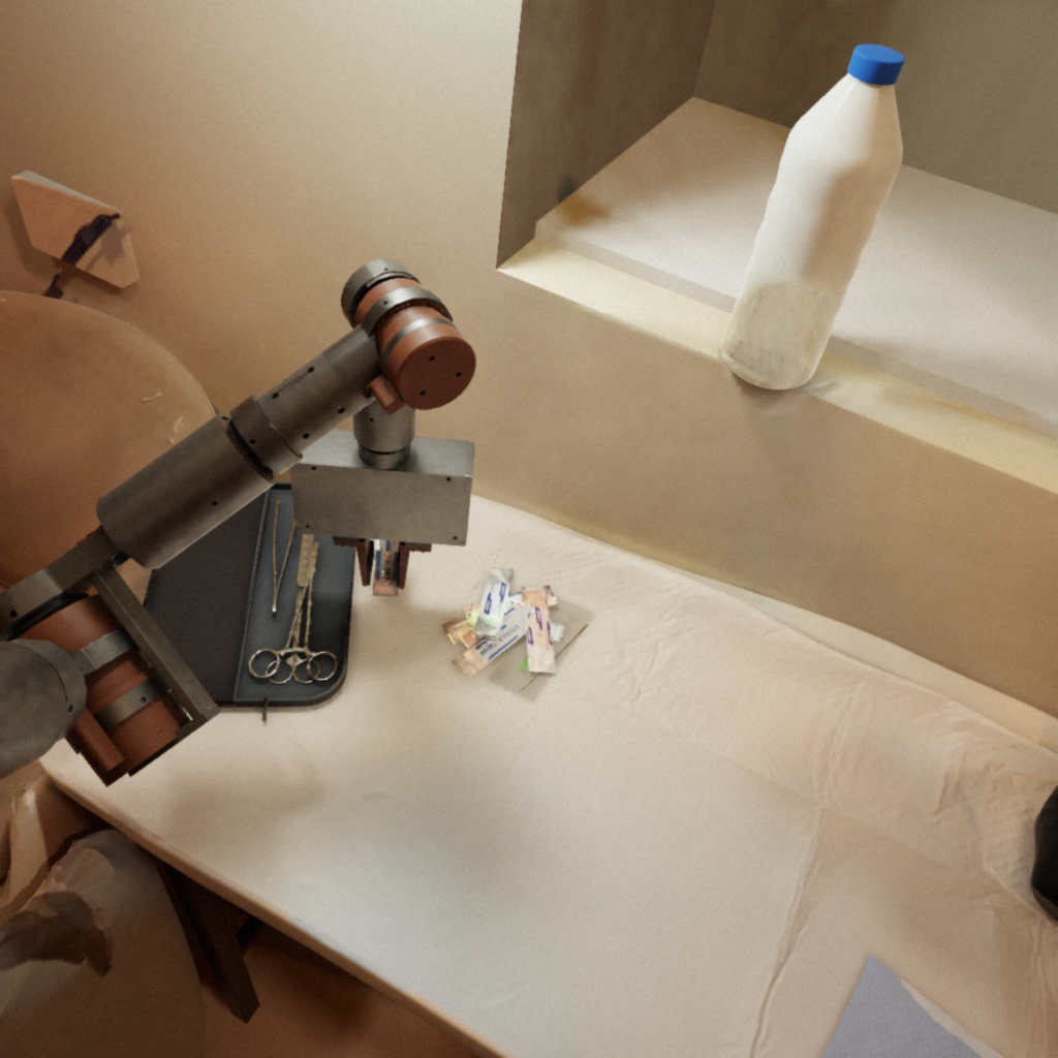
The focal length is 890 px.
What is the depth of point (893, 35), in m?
0.95
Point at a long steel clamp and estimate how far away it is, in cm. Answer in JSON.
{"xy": [313, 555], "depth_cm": 87.6}
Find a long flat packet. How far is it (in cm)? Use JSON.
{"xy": [488, 612], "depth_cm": 85.4}
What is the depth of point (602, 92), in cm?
83.5
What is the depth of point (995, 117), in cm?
94.6
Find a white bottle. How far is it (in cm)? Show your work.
Pixel: (836, 209)
Edge pixels: (765, 387), (867, 82)
Size in pixels = √((867 - 765)² + (387 - 82)²) = 322 px
True size ≈ 22.1 cm
Depth = focal length × true size / size in pixels = 890 × 22.1 / 322 = 61.1 cm
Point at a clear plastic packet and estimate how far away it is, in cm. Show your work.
Pixel: (524, 684)
Edge pixels: (503, 654), (543, 686)
Size in pixels = √((543 - 503)² + (686 - 654)²) = 51 px
True size ≈ 4.9 cm
Depth = focal length × true size / size in pixels = 890 × 4.9 / 51 = 85.5 cm
